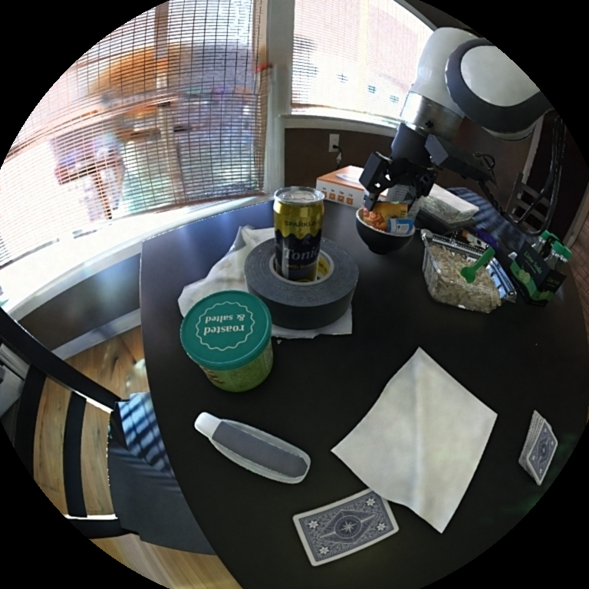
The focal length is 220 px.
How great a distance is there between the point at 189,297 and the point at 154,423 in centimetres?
37.4

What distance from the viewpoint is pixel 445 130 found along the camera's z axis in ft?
0.61

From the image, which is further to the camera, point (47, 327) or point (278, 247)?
point (47, 327)

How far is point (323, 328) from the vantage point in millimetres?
279

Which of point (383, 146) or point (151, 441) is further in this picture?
point (383, 146)

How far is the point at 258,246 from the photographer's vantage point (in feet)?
1.05

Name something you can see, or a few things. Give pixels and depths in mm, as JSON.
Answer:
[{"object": "bottle pack", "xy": [527, 267], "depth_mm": 312}, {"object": "chair", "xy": [146, 493], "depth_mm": 268}, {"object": "white napkin", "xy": [419, 452], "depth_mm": 152}]

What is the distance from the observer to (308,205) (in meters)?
0.21

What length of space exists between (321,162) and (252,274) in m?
1.17

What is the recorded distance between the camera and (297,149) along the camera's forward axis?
3.316 feet

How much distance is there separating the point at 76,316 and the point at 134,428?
3.337 ft

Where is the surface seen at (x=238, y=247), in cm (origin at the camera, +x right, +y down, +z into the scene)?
(-9.2, -7.8, 35.2)

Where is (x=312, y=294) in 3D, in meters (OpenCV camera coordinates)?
(0.021, 0.000, 0.253)

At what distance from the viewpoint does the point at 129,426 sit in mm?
378

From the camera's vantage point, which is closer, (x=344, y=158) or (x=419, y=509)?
(x=419, y=509)

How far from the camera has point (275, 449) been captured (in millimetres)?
127

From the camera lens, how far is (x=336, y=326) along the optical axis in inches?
11.06

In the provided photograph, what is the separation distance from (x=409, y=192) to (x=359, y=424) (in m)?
0.39
